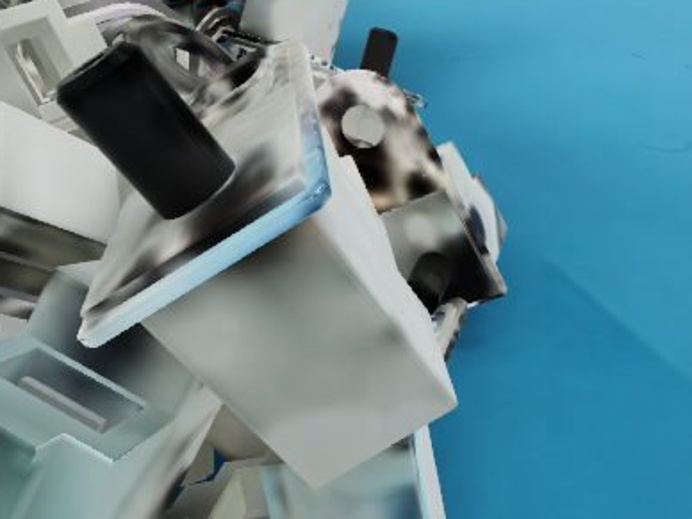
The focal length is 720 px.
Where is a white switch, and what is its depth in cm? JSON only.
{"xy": [302, 245], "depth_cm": 4.4}
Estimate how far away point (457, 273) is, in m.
0.109
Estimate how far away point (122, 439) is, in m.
0.044
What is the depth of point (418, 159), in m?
0.104
